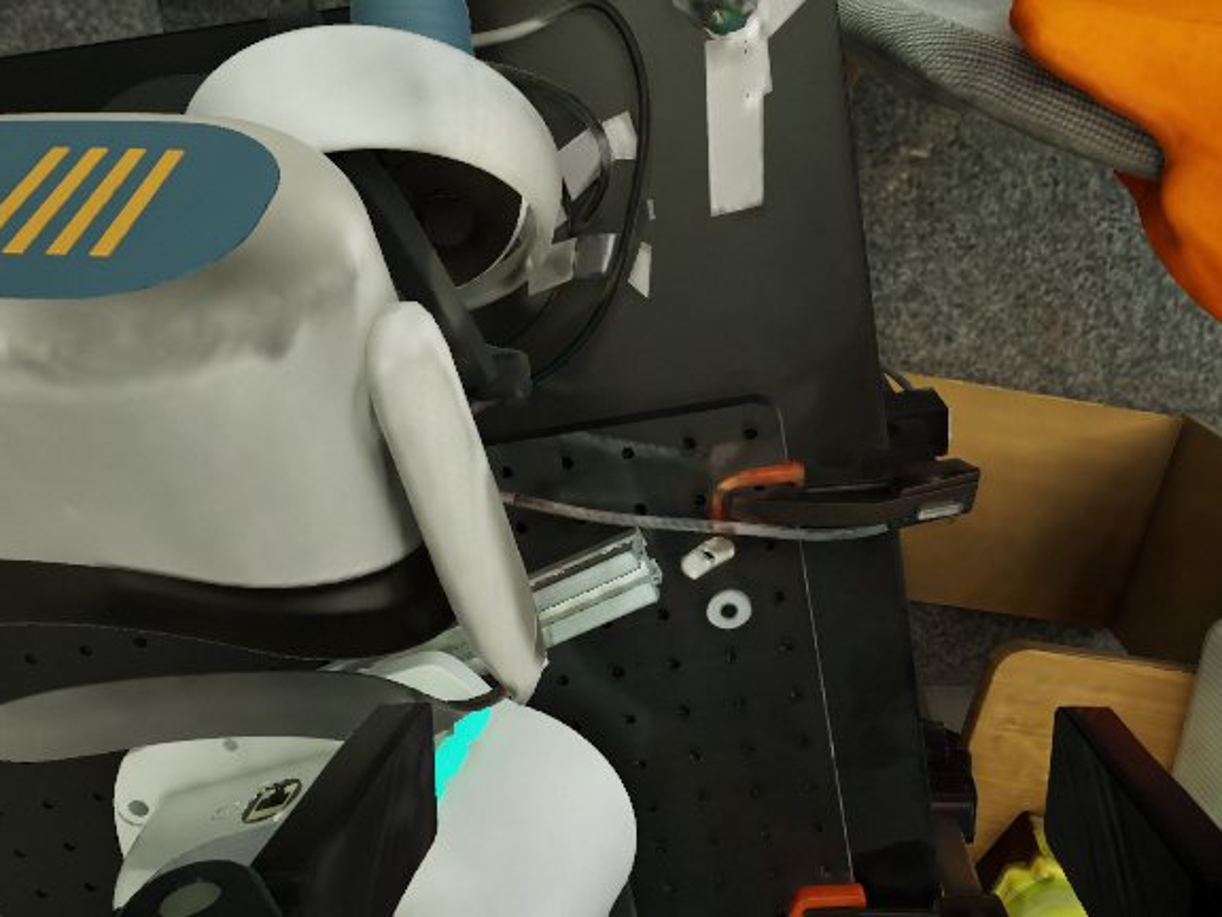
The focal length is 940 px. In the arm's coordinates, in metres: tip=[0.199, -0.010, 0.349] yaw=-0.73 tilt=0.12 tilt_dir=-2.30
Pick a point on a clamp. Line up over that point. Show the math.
Clamp: at (904, 497)
Spot straight below the gripper: (729, 350)
Error right in the picture ≈ 0.067 m
Error up in the picture ≈ -0.048 m
Picture right, in the arm's axes = (cos(yaw), sin(yaw)) = (cos(-0.73), sin(-0.73)) = (0.745, -0.667)
Picture up, in the arm's axes = (-sin(yaw), cos(yaw)) = (0.667, 0.745)
Move = error right · picture right + error up · picture up = 0.067 · (0.745, -0.667) + (-0.048) · (0.667, 0.745) = (0.018, -0.080) m
Goal = tip + move = (0.199, -0.010) + (0.018, -0.080) = (0.217, -0.090) m
Length of the move = √(0.018² + (-0.080)²) = 0.082 m
Lined up before moving (within 0.02 m)? 0.082 ≥ 0.02, so no
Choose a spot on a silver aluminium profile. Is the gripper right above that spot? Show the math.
Silver aluminium profile: at (633, 578)
Spot straight below the gripper: (729, 350)
Error right in the picture ≈ -0.039 m
Error up in the picture ≈ -0.088 m
Picture right, in the arm's axes = (cos(yaw), sin(yaw)) = (cos(-0.73), sin(-0.73)) = (0.745, -0.667)
Picture up, in the arm's axes = (-sin(yaw), cos(yaw)) = (0.667, 0.745)
Move = error right · picture right + error up · picture up = -0.039 · (0.745, -0.667) + (-0.088) · (0.667, 0.745) = (-0.088, -0.040) m
Goal = tip + move = (0.199, -0.010) + (-0.088, -0.040) = (0.111, -0.050) m
Length of the move = √((-0.088)² + (-0.040)²) = 0.097 m
Lined up (within 0.02 m)? 0.097 ≥ 0.02, so no
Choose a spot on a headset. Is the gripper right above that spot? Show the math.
Headset: at (75, 351)
Spot straight below the gripper: (729, 350)
Error right in the picture ≈ -0.105 m
Error up in the picture ≈ 0.051 m
Picture right, in the arm's axes = (cos(yaw), sin(yaw)) = (cos(-0.73), sin(-0.73)) = (0.745, -0.667)
Picture up, in the arm's axes = (-sin(yaw), cos(yaw)) = (0.667, 0.745)
Move = error right · picture right + error up · picture up = -0.105 · (0.745, -0.667) + 0.051 · (0.667, 0.745) = (-0.044, 0.108) m
Goal = tip + move = (0.199, -0.010) + (-0.044, 0.108) = (0.155, 0.098) m
Length of the move = √((-0.044)² + 0.108²) = 0.117 m
Lined up (within 0.02 m)? 0.117 ≥ 0.02, so no
